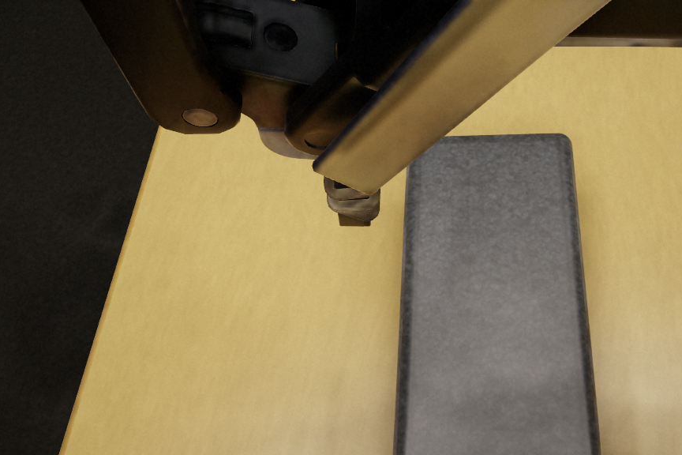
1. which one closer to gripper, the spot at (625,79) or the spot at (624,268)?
the spot at (624,268)
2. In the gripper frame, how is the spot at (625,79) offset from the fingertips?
5cm to the right / 8cm up / 7cm forward
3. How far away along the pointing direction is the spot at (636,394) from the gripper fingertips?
6cm
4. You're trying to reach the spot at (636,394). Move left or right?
right
